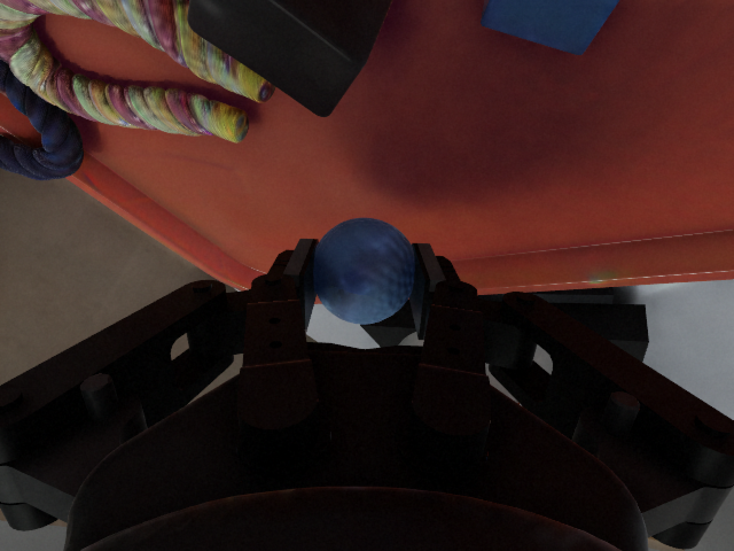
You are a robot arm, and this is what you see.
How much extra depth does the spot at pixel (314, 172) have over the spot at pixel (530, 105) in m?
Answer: About 0.059 metres.
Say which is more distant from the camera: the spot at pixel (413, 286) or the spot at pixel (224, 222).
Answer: The spot at pixel (224, 222).
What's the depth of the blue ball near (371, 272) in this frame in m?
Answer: About 0.132 metres.
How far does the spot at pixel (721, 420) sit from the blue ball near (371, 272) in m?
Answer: About 0.091 metres.
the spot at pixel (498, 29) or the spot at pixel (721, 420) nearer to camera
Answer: The spot at pixel (721, 420).
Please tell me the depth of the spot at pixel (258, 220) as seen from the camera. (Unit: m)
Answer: About 0.250 metres.
